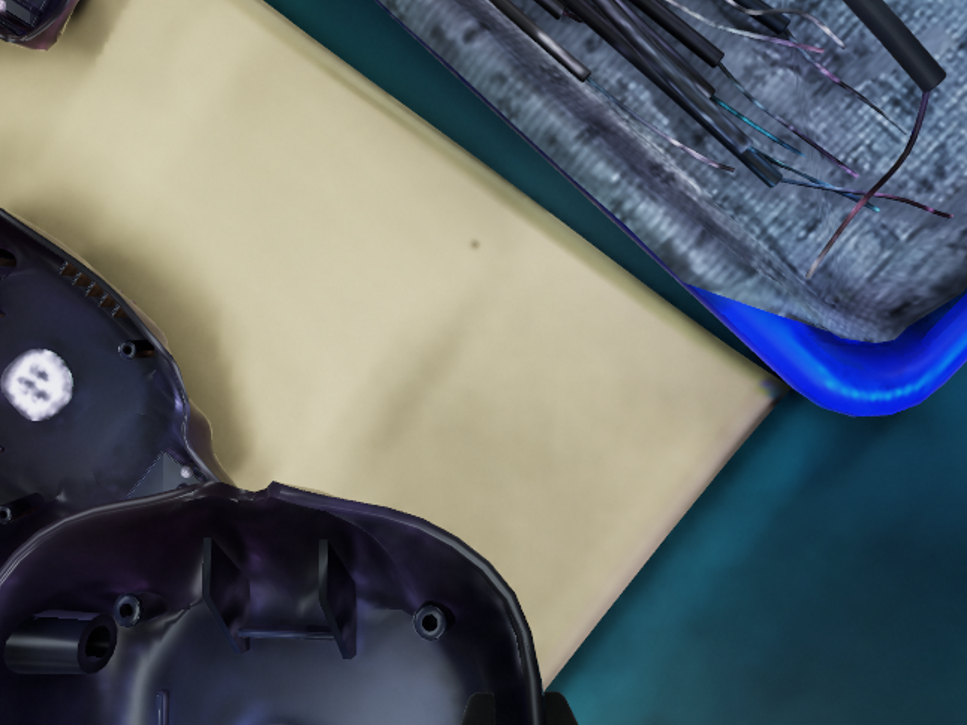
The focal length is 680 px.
For the fingers to line up with the black cable at 654,6, the hand should shift 5 centimeters to the right.
In the pointing direction, the distance still to close between the jaws and the black cable at 654,6 is 16 centimeters.
The up/down move of the end effector in its own frame that lines it up with the black cable at 654,6 is 9 centimeters up.
